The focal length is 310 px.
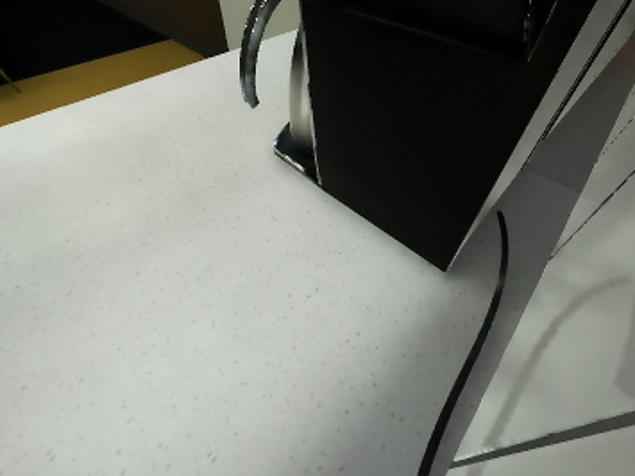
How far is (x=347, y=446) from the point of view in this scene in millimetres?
223

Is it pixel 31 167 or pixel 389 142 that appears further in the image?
pixel 31 167

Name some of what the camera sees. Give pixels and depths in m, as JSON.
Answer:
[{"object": "coffee carafe", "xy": [247, 81], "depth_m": 0.297}]

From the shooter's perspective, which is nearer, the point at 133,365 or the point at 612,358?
the point at 612,358

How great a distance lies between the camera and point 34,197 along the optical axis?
0.353 metres

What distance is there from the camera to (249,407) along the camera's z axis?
23.7cm

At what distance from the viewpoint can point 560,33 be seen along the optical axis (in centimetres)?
12.8

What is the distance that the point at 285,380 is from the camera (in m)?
0.246

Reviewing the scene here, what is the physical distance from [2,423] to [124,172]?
247 millimetres

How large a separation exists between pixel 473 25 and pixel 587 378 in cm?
17.6

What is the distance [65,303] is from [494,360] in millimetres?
350

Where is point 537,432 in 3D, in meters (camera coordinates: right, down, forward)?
(0.086, 0.073, 0.130)

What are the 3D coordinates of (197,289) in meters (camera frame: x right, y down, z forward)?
(-0.104, 0.041, 0.288)

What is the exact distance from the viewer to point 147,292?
0.287 m

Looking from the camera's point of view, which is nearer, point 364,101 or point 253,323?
point 364,101

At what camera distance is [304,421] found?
231 mm

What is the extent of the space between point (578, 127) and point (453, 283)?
0.368m

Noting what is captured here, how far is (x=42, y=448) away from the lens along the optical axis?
0.740 ft
